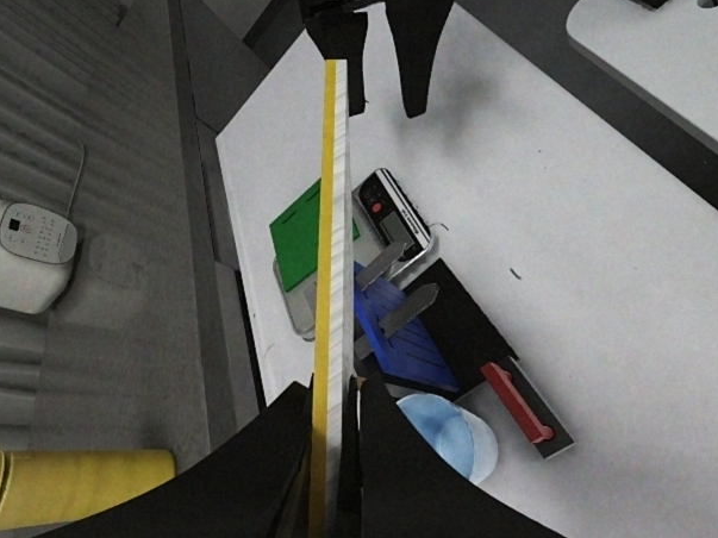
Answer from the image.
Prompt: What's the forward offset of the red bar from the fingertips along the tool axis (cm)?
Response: ~13.6cm.

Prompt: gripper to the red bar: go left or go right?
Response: Right.

